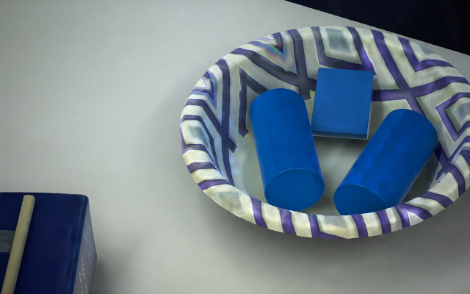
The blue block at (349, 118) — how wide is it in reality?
approx. 3 cm
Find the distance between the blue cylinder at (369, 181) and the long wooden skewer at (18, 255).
approx. 17 cm
